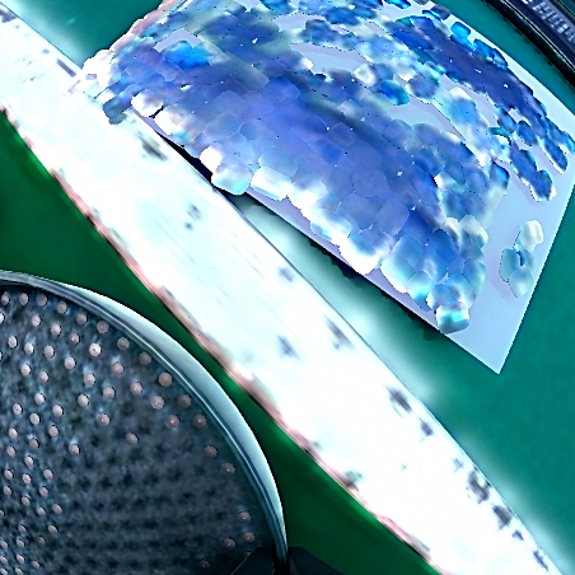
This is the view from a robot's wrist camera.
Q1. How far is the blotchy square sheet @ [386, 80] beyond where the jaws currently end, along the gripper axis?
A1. Approximately 4.6 centimeters

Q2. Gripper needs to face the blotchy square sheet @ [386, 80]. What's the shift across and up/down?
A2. 4.4 centimeters right, then 14.4 centimeters up

